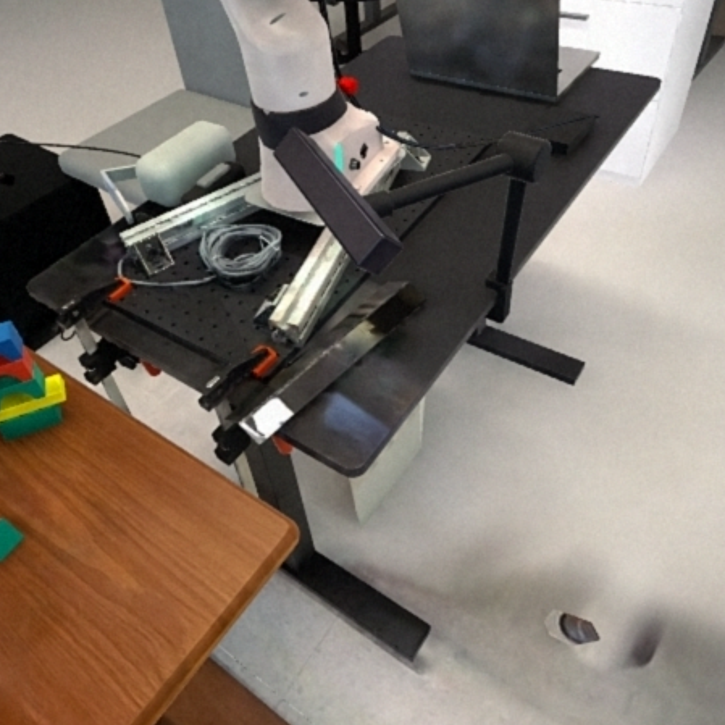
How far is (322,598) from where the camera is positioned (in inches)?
51.65

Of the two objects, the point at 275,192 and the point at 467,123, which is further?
the point at 467,123

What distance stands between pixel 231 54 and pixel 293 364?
4.229 ft

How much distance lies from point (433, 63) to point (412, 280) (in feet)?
1.975

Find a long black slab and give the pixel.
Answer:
(278, 404)

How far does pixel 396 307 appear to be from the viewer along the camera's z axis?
81.4 centimetres

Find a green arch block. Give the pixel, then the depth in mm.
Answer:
(5, 386), 649 mm

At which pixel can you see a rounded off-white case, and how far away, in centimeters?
(213, 146), 103.2 centimeters

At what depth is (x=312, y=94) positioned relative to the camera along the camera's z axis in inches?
30.87

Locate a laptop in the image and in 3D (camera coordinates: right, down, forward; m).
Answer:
(483, 34), at (0.213, -0.578, 1.119)

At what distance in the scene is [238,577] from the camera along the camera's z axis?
57.7 cm

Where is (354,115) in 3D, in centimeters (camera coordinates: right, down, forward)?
(-1.2, -34.0, 87.3)

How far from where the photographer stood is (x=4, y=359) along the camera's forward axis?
2.081 ft

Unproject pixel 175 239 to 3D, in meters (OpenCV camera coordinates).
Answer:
(-0.274, -0.179, 0.926)

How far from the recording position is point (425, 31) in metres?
1.181

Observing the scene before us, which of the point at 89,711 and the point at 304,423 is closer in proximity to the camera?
the point at 89,711

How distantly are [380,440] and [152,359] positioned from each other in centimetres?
31.4

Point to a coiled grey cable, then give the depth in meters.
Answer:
(251,267), 0.846 meters

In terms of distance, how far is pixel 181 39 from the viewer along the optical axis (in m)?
1.796

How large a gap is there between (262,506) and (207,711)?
2.396 ft

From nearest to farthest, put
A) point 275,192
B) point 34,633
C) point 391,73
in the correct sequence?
point 34,633 → point 275,192 → point 391,73

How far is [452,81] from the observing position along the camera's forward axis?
1248 millimetres
